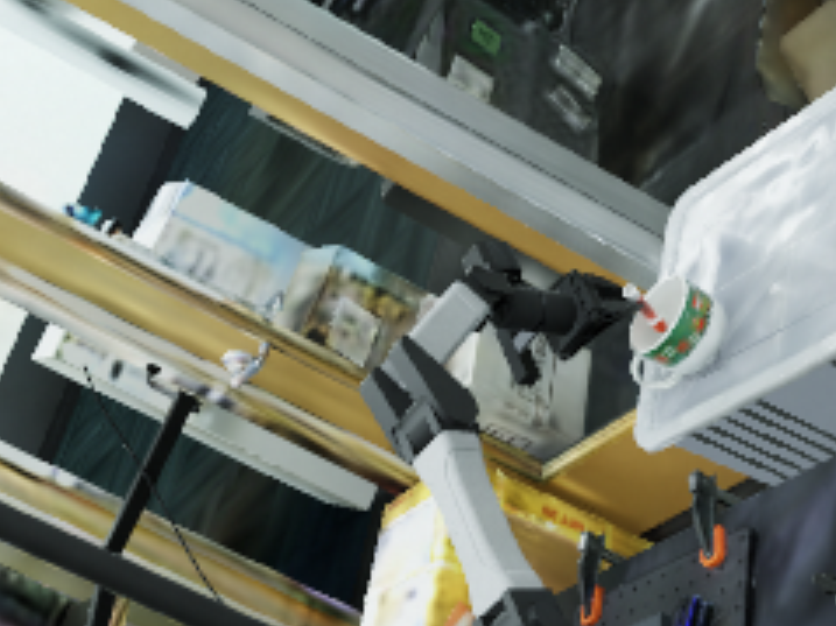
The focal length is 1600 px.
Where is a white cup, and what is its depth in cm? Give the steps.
Position in the image: (676, 347)
Edges: (633, 374), (709, 297)
Apparent size = sqrt((709 - 633)**2 + (374 - 297)**2) = 108 px
Physical size ~ 14.8 cm
Distance from the camera = focal length * physical size / apparent size = 1600 * 14.8 / 108 = 219.3 cm
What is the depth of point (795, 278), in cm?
206.5
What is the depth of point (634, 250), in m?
2.496
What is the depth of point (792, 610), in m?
1.516
